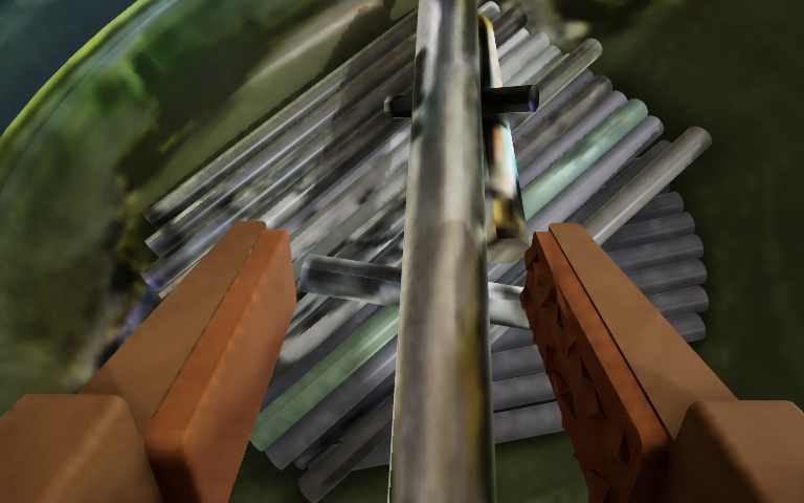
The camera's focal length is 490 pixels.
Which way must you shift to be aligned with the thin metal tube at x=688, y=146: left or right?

Right

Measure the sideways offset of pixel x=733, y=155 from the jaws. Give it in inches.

3.7 in to the right

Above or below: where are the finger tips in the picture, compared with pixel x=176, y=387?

Above

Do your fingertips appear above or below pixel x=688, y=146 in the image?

Below

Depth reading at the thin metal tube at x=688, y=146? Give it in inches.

5.0 in

